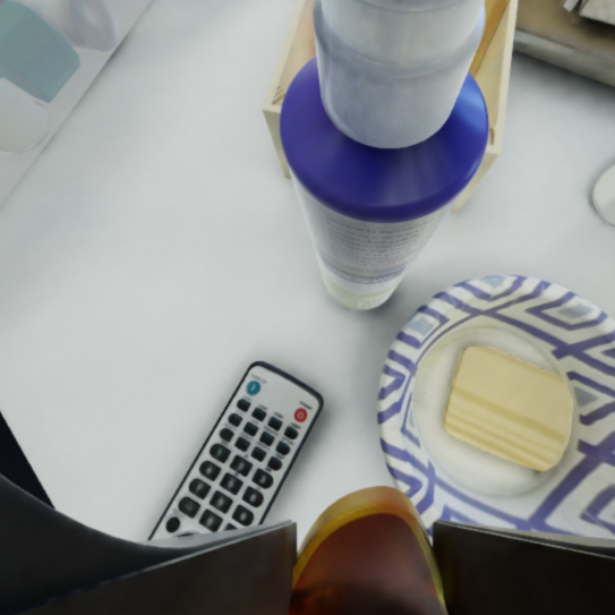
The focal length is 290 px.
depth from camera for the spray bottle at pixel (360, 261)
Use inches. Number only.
3.7
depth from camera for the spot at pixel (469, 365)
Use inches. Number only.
6.5
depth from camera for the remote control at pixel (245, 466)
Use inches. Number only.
6.6
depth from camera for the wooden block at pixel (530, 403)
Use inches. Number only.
6.1
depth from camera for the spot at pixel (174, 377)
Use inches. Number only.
8.0
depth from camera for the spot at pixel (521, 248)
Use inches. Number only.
7.1
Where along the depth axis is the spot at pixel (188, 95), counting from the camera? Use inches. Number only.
9.5
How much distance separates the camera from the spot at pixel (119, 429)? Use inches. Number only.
8.0
